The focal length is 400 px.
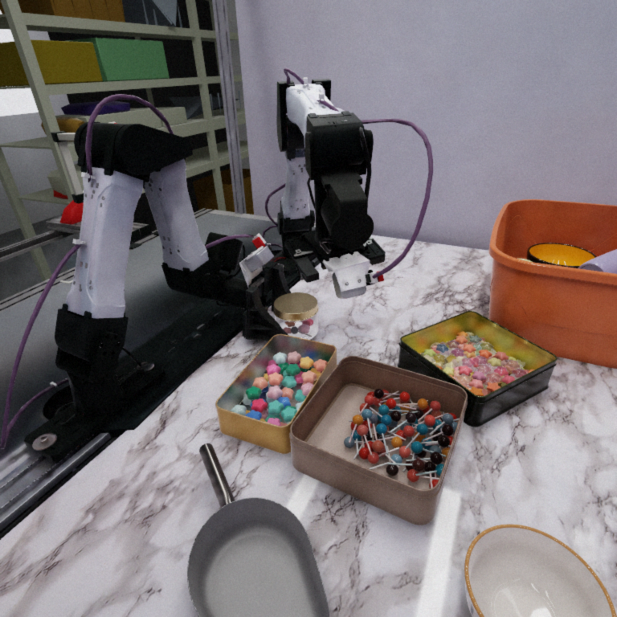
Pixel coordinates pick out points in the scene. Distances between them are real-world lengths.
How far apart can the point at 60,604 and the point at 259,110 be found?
125.2 cm

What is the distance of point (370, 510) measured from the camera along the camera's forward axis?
46.2cm

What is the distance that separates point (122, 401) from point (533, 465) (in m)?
0.572

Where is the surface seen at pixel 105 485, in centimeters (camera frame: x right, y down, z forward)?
(-25.3, 22.1, 50.6)

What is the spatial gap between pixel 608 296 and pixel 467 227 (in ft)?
1.866

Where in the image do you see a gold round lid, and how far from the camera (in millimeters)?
(287, 309), 732 millimeters

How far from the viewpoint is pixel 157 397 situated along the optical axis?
0.637 m

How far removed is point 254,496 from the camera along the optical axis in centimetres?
48.4

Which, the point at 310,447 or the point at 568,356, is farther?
the point at 568,356

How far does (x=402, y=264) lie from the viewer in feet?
3.388

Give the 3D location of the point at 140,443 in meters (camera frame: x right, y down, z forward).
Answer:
(-0.233, 0.188, 0.561)

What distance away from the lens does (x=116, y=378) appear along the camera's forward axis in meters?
0.600

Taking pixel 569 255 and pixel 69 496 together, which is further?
pixel 569 255

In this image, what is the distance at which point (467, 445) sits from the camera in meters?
0.535

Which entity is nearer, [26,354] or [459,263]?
[26,354]

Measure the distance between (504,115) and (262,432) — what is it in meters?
0.927

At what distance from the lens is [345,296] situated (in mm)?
583

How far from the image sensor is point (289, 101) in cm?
67.6
